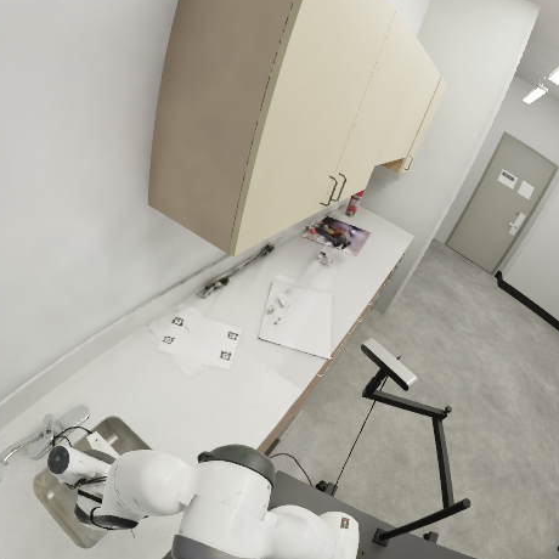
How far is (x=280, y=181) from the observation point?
78.9 cm

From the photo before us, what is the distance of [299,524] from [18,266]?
31.15 inches

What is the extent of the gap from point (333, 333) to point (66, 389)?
109.2 cm

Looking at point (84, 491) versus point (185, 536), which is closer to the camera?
point (185, 536)

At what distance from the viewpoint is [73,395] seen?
866 mm

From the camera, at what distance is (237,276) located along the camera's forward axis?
154.9cm

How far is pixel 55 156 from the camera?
0.569 m

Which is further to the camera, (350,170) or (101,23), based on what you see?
(350,170)

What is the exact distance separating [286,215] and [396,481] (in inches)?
71.49

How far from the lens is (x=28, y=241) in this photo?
0.608 metres

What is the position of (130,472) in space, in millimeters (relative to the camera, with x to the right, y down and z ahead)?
(-214, 264, 367)

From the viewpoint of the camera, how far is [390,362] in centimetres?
74.6

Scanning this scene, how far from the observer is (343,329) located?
56.52 inches

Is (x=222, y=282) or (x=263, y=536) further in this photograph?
(x=222, y=282)

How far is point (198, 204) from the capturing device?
790 millimetres

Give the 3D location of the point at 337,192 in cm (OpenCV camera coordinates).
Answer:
(21.7, -33.4, 120.1)

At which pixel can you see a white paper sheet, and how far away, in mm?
[204,337], 1207 mm

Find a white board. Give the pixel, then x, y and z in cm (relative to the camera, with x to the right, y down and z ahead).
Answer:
(303, 331), at (10.0, 21.7, 135.6)

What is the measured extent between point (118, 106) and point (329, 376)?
2145 millimetres
